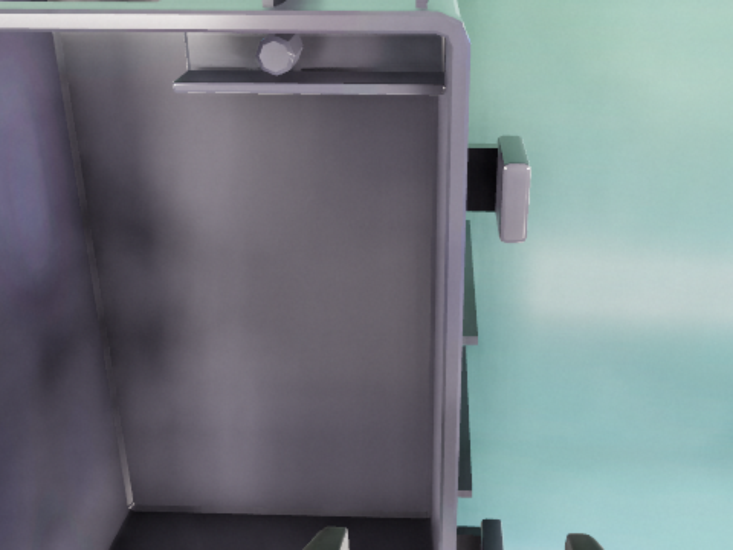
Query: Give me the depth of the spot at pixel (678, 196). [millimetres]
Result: 172
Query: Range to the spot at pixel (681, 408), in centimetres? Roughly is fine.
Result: 19
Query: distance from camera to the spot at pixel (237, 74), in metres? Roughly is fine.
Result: 0.12
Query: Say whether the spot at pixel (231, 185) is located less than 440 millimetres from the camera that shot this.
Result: Yes
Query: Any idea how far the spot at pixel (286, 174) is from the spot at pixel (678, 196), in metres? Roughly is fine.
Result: 0.08
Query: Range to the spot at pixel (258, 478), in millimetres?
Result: 206
